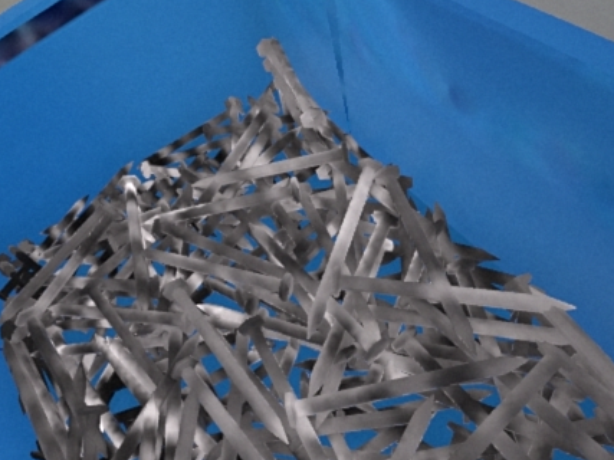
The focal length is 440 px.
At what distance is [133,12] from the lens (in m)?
0.08

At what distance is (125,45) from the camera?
0.09 m

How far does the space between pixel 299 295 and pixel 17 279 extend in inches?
2.70

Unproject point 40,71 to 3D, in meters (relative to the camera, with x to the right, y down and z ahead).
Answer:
(-0.053, -0.031, 0.079)

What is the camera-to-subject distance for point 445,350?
0.07 m

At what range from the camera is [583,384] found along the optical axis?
0.193ft

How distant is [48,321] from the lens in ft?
0.27

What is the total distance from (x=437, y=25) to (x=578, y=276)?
0.126ft

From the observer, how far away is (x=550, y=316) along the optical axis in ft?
0.20

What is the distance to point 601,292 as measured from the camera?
6.3 centimetres

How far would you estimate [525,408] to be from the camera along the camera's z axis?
72 mm

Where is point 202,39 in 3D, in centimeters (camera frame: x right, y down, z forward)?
(-2.4, -4.3, 9.3)

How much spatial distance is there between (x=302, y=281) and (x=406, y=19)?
39mm

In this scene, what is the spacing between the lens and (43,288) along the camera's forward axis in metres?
0.09

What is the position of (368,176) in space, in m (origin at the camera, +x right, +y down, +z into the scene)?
(0.009, -0.009, 0.073)

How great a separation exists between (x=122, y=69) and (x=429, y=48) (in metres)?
0.06

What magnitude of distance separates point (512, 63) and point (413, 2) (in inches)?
0.58
